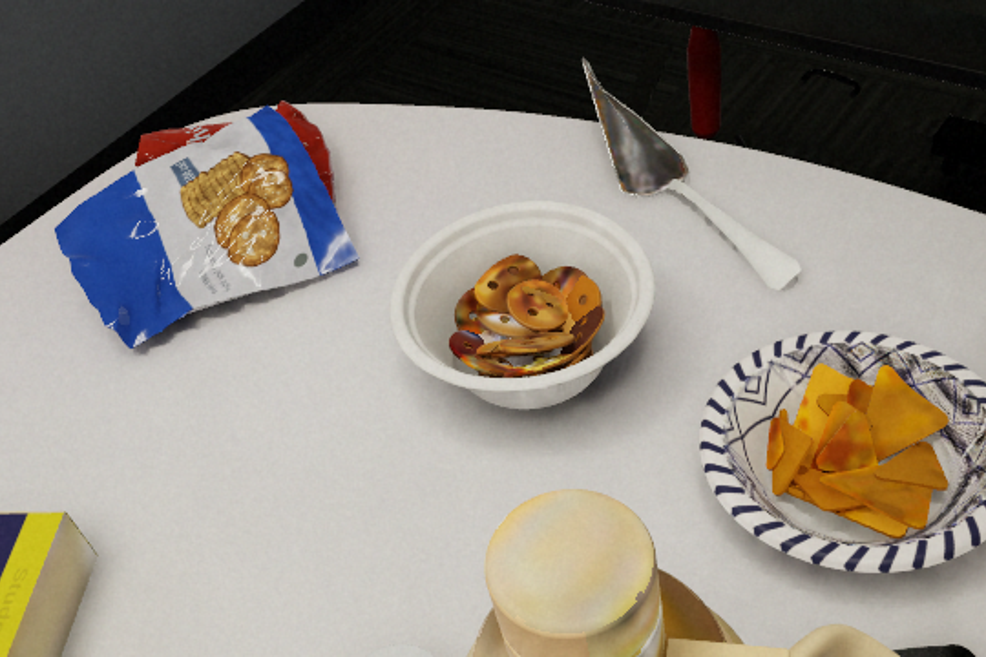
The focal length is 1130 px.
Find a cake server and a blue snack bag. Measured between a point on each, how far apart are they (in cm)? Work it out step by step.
Cake server: pixel (660, 161), depth ≈ 75.8 cm
Blue snack bag: pixel (203, 201), depth ≈ 76.4 cm
Offset across the image ≈ 30.9 cm
Depth offset = 76.4 - 75.8 = 0.6 cm
Distance = sqrt(offset across the image^2 + depth offset^2) = sqrt(30.9^2 + 0.6^2) = 30.9 cm
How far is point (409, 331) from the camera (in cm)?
62.0
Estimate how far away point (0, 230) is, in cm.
206.8
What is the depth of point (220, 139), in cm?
79.1
